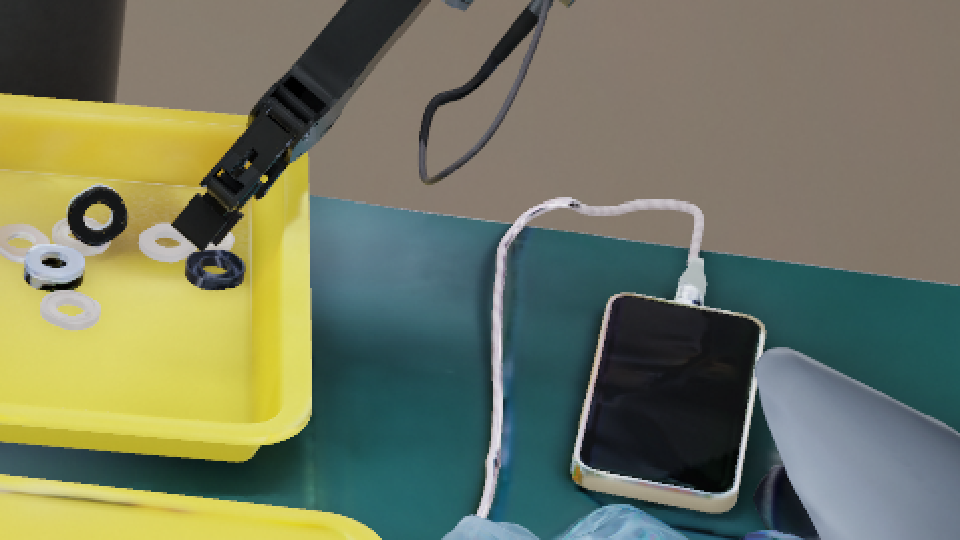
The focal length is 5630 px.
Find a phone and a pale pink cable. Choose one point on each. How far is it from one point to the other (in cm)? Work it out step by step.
Phone: pixel (657, 434), depth ≈ 251.2 cm
Pale pink cable: pixel (514, 232), depth ≈ 264.6 cm
Offset across the image ≈ 10.2 cm
Depth offset = 264.6 - 251.2 = 13.4 cm
Distance = sqrt(offset across the image^2 + depth offset^2) = sqrt(10.2^2 + 13.4^2) = 16.8 cm
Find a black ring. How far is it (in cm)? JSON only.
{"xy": [228, 279], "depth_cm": 258.6}
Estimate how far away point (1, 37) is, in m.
2.732
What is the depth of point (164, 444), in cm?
247.1
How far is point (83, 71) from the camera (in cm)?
277.5
